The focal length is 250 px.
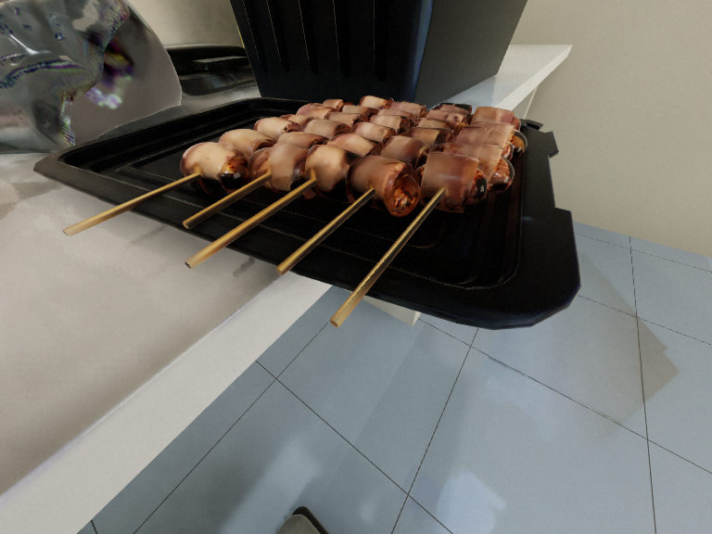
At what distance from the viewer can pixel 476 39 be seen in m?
0.41

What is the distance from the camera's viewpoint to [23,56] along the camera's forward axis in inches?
9.82

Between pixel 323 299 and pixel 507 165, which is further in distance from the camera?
pixel 323 299

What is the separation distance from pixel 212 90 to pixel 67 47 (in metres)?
0.31

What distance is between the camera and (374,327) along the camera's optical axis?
1116mm

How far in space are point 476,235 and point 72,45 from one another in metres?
0.45

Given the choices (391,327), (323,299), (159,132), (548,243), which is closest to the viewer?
(548,243)

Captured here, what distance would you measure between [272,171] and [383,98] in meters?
0.19

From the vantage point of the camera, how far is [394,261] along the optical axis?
0.14 metres

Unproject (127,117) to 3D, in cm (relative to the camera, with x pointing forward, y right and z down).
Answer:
(34.0, -31.5, -20.7)

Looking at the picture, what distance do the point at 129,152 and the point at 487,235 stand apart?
354 mm

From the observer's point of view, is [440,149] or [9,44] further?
[9,44]

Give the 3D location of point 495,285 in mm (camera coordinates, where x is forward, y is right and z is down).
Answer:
(103, 58, 8)

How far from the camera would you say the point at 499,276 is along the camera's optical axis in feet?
0.39

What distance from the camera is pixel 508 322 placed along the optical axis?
89 mm

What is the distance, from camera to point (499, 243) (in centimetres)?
13.8

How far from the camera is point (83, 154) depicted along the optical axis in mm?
240
